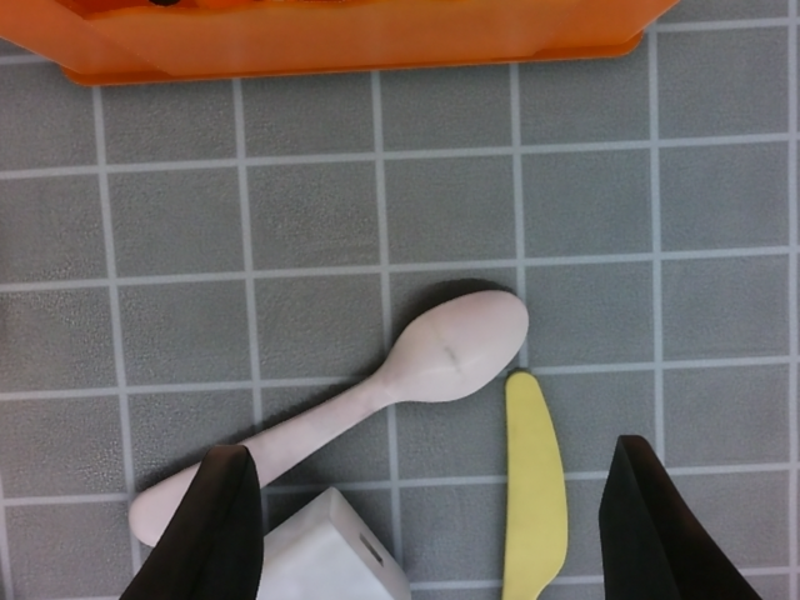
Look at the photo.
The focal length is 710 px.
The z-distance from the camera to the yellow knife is ten inches.
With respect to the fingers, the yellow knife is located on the right.
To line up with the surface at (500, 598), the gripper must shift right.
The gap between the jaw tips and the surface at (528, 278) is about six inches.
